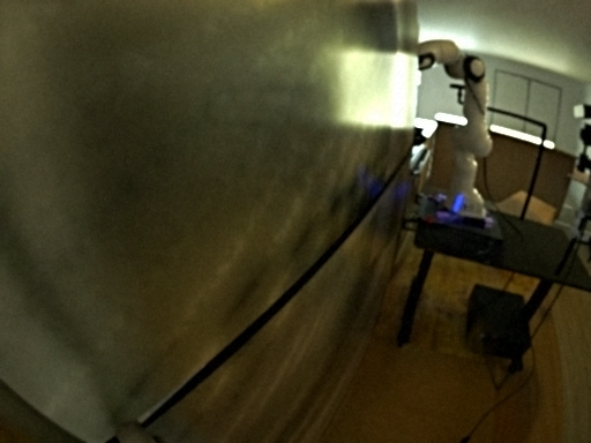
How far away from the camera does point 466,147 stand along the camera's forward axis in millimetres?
921

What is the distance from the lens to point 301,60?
0.419 feet

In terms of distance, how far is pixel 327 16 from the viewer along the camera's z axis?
133 millimetres

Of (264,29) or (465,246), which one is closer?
(264,29)

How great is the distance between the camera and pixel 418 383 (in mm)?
1126

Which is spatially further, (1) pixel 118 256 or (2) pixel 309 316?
(2) pixel 309 316

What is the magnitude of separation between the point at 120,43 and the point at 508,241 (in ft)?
4.63

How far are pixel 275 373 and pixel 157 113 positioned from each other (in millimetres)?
222

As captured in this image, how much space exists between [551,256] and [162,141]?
1486 mm

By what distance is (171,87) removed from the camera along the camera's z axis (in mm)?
76

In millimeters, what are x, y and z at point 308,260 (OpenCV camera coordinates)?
(10, 30, 200)

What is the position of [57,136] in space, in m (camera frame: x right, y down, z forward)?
(-0.068, -0.024, 0.050)

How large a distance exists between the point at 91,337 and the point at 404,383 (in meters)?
1.51

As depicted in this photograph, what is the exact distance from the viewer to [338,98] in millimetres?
173

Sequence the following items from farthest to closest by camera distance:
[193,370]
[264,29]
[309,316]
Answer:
1. [309,316]
2. [193,370]
3. [264,29]

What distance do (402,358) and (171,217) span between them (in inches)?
62.31

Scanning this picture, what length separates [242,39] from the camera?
0.09m

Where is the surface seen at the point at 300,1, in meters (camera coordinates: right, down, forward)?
(0.003, -0.123, 0.110)

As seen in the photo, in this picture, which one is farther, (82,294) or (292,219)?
(292,219)

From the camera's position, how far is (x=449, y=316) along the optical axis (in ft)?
4.93

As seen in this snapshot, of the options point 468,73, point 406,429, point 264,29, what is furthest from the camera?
point 406,429

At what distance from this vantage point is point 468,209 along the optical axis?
1.03m

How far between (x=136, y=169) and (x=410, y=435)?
1.45m
